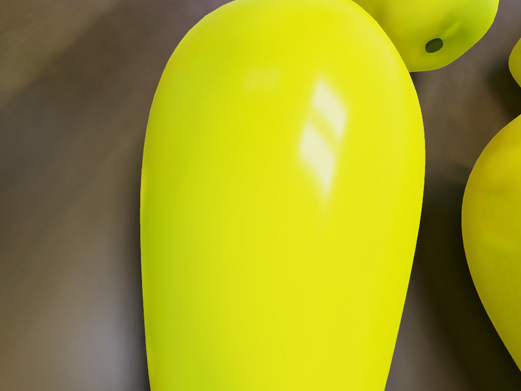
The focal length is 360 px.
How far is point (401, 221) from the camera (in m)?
0.07
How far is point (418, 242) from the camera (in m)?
0.13
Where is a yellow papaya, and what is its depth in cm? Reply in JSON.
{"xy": [306, 278], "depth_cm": 5.6}
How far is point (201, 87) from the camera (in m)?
0.07
